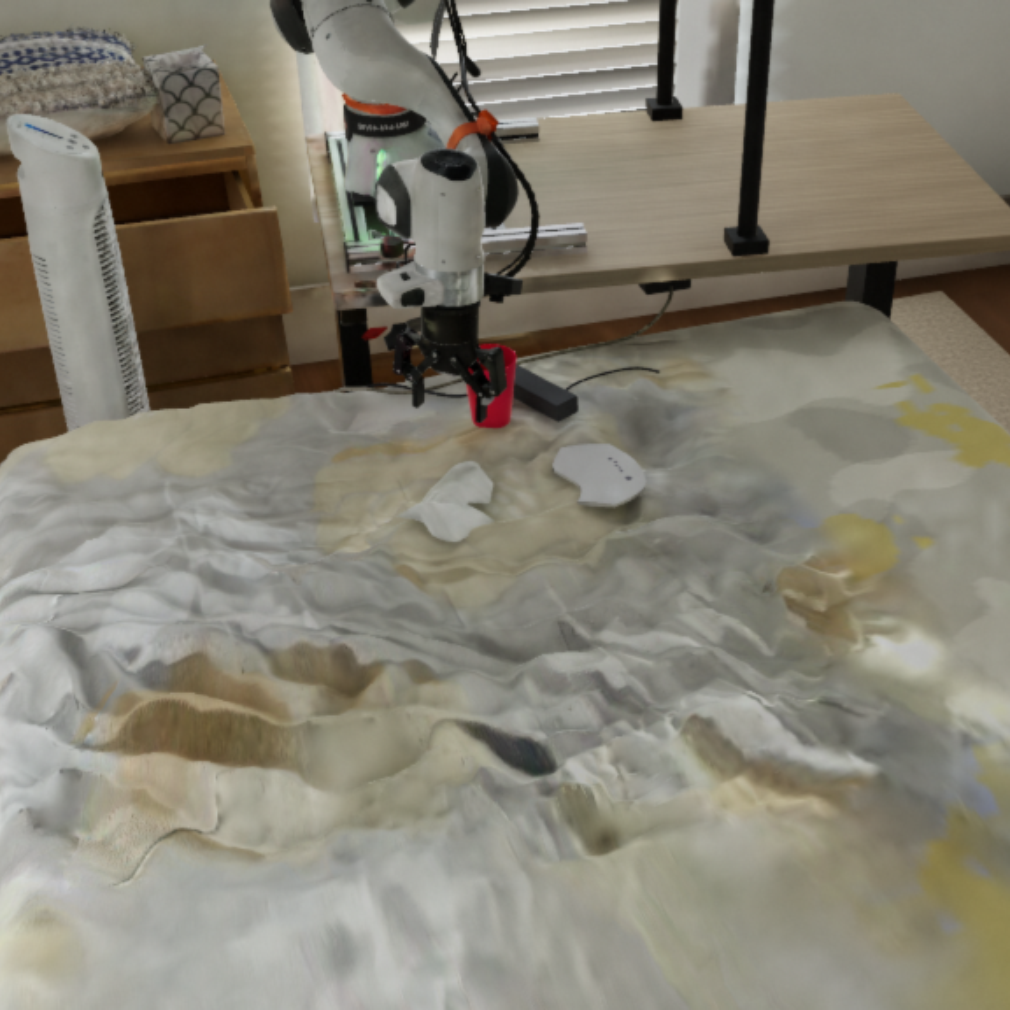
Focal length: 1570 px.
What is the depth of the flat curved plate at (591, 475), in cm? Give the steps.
Physical size ≈ 11.9 cm
Edges: (558, 475), (643, 475)
Size in the image = 643 - 558 = 85 px
Distance = focal length · physical size / size in the image = 1570 · 11.9 / 85 = 219.8 cm
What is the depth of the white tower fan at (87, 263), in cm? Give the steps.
Physical size ≈ 13.4 cm
Edges: (35, 274), (120, 257)
Size in the image = √((120 - 35)² + (274 - 257)²) = 87 px
Distance = focal length · physical size / size in the image = 1570 · 13.4 / 87 = 241.8 cm
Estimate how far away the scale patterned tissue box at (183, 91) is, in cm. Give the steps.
Physical size ≈ 13.5 cm
Edges: (180, 66), (190, 139)
Size in the image = √((190 - 180)² + (139 - 66)²) = 74 px
Distance = focal length · physical size / size in the image = 1570 · 13.5 / 74 = 286.4 cm
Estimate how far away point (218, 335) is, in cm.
311.1
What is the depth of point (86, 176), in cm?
240.7
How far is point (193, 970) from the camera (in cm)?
147.5
